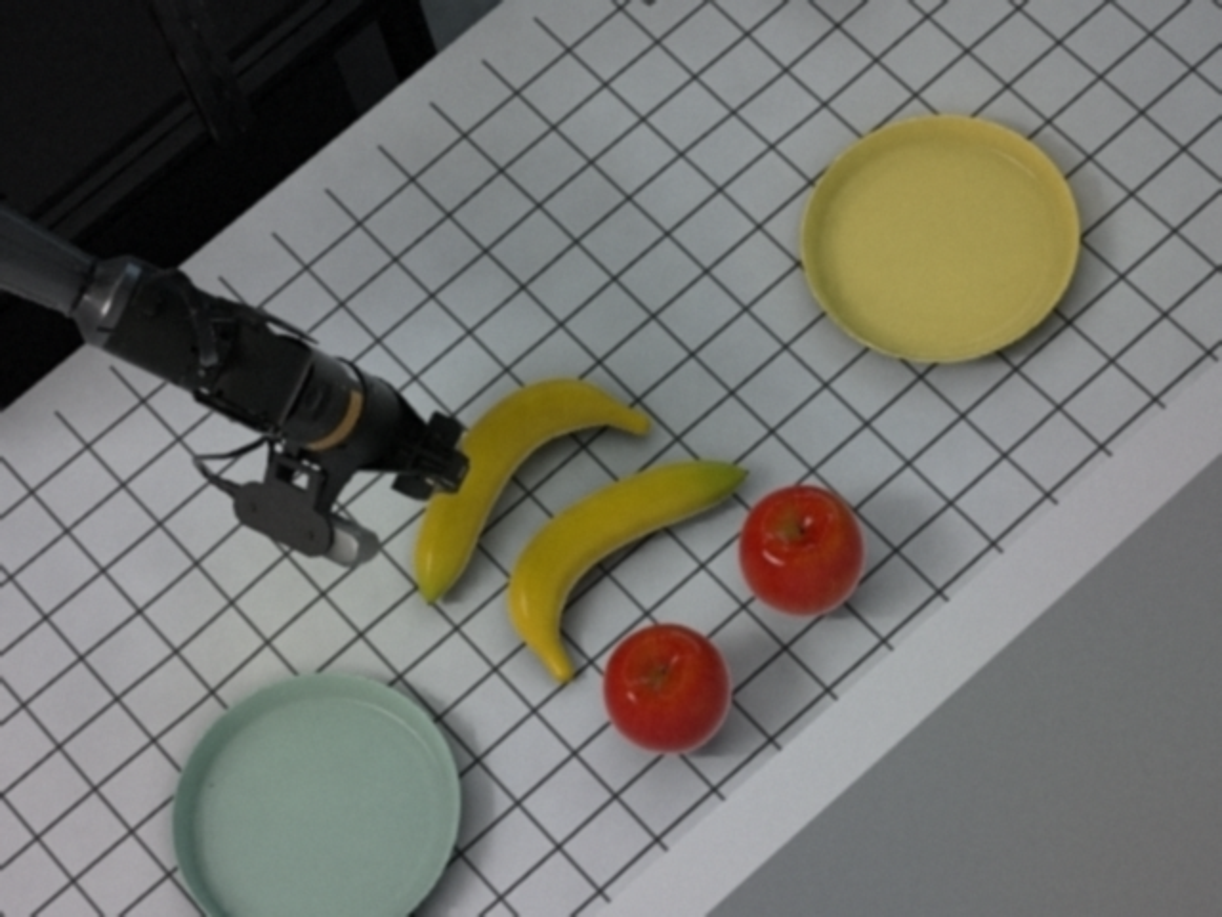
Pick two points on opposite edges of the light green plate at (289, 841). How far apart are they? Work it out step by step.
True span: about 18.4 cm
Edges: (174, 794), (460, 794)
Span in pixels = 460 - 174 = 286 px
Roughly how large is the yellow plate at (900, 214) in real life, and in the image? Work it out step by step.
True span: about 18.0 cm
Edges: (847, 332), (1033, 145)
Span in pixels = sqrt((1033 - 847)^2 + (332 - 145)^2) = 264 px
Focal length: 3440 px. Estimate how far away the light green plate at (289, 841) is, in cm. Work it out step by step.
Depth = focal length * true span / span in pixels = 3440 * 18.4 / 286 = 221.3 cm
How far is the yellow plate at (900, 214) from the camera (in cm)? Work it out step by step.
Depth = focal length * true span / span in pixels = 3440 * 18.0 / 264 = 234.5 cm
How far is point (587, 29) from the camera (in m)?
2.410
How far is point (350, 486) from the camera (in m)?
2.288
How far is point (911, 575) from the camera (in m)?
2.208
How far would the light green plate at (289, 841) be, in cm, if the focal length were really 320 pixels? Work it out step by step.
Depth = focal length * true span / span in pixels = 320 * 18.4 / 286 = 20.6 cm
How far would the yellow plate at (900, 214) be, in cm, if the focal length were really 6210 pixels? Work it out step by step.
Depth = focal length * true span / span in pixels = 6210 * 18.0 / 264 = 423.4 cm
